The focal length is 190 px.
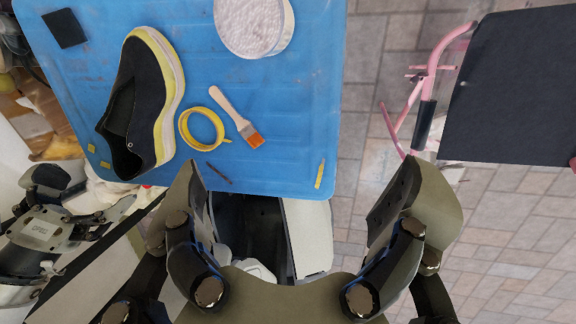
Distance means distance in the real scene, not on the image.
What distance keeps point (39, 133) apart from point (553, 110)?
172.4cm

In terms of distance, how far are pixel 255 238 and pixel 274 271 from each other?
15.0 centimetres

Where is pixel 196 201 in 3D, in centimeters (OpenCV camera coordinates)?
(-5.0, 2.1, 10.5)

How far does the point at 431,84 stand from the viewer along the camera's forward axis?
1.477 ft

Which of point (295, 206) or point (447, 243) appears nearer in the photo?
point (447, 243)

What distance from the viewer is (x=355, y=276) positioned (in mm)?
64

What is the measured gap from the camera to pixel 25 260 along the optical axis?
25.0 cm

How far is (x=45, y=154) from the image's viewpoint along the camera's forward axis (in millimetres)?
792

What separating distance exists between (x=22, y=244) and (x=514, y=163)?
1.035 meters

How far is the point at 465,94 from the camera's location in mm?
497

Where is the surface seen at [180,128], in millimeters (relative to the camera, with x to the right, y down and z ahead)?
(-216, -68, 388)

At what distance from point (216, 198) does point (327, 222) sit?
1.396 ft

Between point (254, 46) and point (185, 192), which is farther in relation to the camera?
point (254, 46)

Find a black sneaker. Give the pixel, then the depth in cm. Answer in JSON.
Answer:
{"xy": [150, 131], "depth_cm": 34.5}

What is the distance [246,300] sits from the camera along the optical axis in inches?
2.32

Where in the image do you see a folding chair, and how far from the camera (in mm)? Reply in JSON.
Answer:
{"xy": [525, 65], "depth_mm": 448}

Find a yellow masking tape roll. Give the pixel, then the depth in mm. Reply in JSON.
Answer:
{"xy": [197, 109], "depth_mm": 363}

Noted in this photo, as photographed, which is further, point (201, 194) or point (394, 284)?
point (201, 194)

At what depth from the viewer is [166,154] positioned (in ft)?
1.352

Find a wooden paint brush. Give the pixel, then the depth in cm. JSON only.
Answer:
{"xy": [254, 137], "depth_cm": 38.4}

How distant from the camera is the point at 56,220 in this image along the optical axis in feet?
0.905
